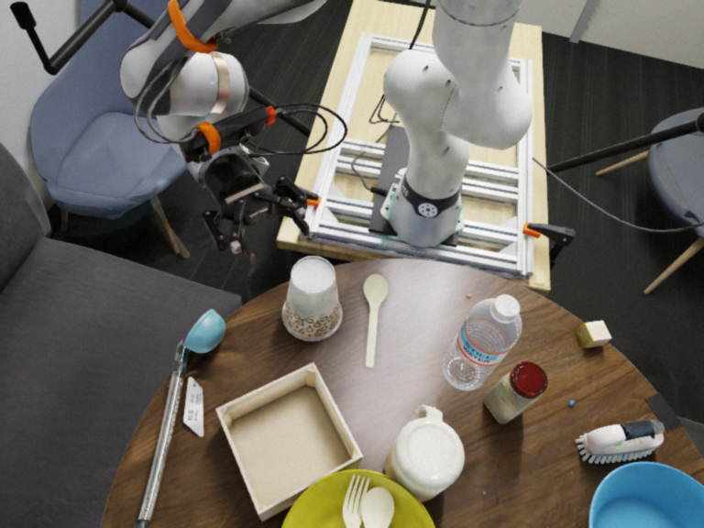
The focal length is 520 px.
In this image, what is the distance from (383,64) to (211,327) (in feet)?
3.575

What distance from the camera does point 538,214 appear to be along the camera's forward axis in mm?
1229

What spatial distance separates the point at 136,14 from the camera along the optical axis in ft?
3.273

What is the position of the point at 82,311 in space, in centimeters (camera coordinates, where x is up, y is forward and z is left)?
(-13.2, 144.2, 75.4)

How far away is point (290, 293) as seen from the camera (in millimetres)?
690

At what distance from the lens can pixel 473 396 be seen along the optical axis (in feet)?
2.346

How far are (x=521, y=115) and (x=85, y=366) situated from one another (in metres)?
1.218

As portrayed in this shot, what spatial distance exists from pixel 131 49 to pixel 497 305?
0.583 metres

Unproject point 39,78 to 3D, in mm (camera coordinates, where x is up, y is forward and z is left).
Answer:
(618, 1718, 1039)

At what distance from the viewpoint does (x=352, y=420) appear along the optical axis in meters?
0.685

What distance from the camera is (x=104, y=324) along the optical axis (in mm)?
1428

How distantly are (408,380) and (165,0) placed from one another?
1629 millimetres

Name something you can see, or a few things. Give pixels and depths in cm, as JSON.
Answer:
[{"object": "plastic water bottle", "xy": [478, 352], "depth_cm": 61.1}, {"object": "patterned cup", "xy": [308, 302], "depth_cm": 67.2}, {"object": "tan wooden box", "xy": [297, 447], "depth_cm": 65.6}, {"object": "spoon", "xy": [378, 506], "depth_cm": 59.1}, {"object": "ladle", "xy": [163, 448], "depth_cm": 61.8}, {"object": "white mug", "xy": [437, 461], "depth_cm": 56.8}]

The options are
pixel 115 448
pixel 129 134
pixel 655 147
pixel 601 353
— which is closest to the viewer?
pixel 601 353

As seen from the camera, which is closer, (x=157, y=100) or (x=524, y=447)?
(x=157, y=100)

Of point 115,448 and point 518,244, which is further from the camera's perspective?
point 115,448

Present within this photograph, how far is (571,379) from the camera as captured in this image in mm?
739

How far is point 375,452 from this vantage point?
26.18 inches
